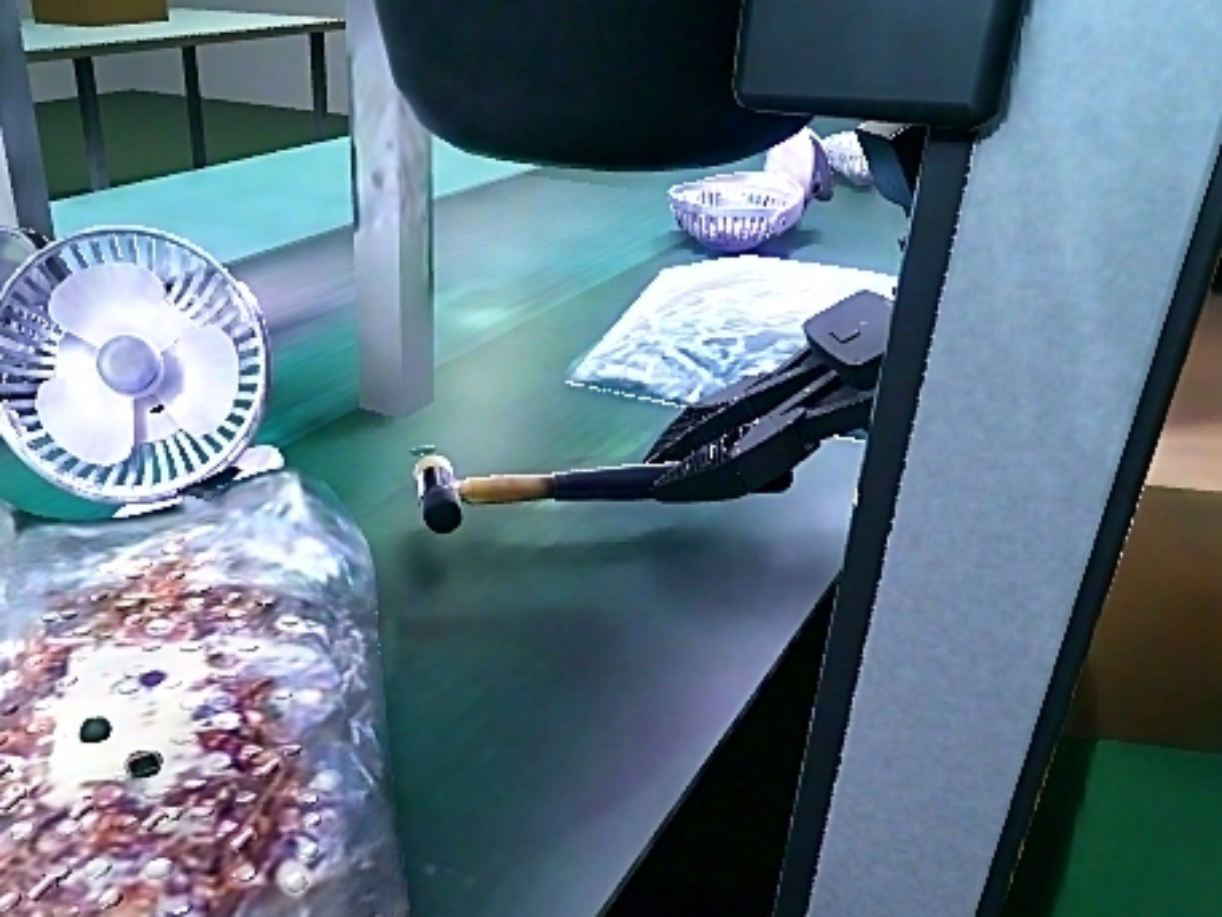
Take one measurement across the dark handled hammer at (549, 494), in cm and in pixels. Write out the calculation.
Physical span ≈ 14.1 cm
Edge pixels: (418, 494), (651, 494)
Apparent span = 651 - 418 = 233 px
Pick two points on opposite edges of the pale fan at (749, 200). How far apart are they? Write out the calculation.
Physical span ≈ 19.2 cm
Edge pixels: (683, 230), (830, 164)
Apparent span = sqrt((830 - 683)^2 + (230 - 164)^2) = 161 px
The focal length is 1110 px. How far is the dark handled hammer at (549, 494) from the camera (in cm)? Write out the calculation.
Depth = focal length * physical span / apparent span = 1110 * 14.1 / 233 = 67.2 cm
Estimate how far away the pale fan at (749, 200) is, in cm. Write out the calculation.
Depth = focal length * physical span / apparent span = 1110 * 19.2 / 161 = 132.4 cm
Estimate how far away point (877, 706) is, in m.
0.47
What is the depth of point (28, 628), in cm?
55.7
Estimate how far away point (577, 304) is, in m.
1.11
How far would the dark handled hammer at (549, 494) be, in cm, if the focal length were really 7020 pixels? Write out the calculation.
Depth = focal length * physical span / apparent span = 7020 * 14.1 / 233 = 424.8 cm
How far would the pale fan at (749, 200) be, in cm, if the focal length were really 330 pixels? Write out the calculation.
Depth = focal length * physical span / apparent span = 330 * 19.2 / 161 = 39.4 cm
